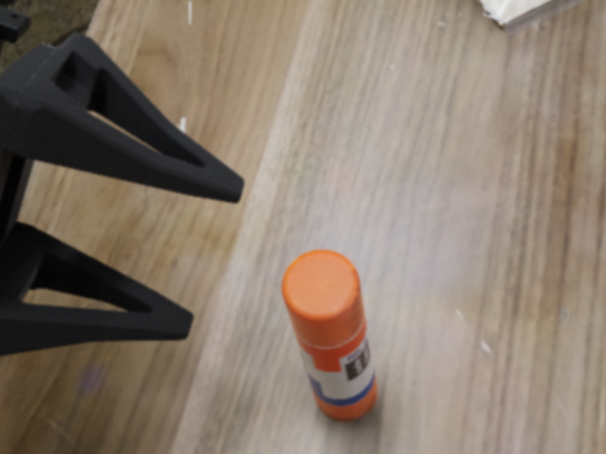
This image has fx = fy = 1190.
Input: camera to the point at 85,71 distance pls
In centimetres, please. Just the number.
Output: 39.7
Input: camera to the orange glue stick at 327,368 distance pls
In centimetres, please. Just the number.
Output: 43.3
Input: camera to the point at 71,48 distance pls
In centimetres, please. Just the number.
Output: 39.5
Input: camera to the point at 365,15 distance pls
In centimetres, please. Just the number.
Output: 58.2
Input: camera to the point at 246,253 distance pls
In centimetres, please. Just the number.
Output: 52.8
